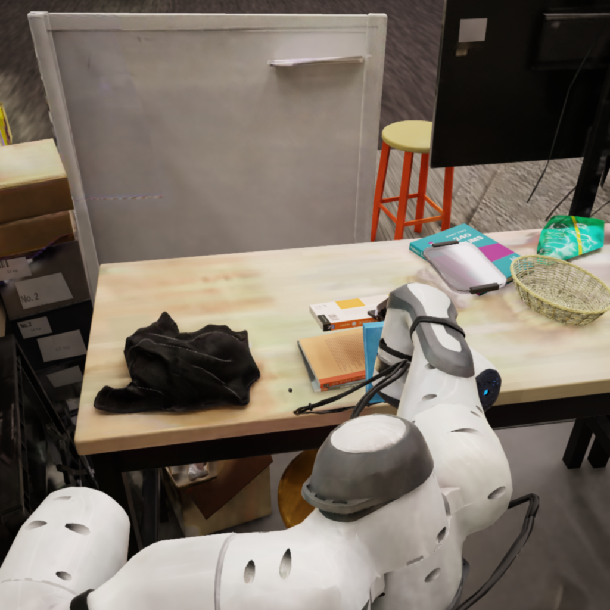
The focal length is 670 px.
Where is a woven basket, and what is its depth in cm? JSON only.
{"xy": [558, 312], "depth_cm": 143.1}
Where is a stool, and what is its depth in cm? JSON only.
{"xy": [416, 147], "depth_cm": 306.8}
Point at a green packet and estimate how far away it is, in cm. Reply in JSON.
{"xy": [565, 229], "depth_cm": 174.8}
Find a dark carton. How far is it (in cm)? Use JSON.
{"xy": [58, 282], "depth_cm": 199.4}
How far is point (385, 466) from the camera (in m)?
0.554
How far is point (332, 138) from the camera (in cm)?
233.8
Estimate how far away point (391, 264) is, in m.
1.652
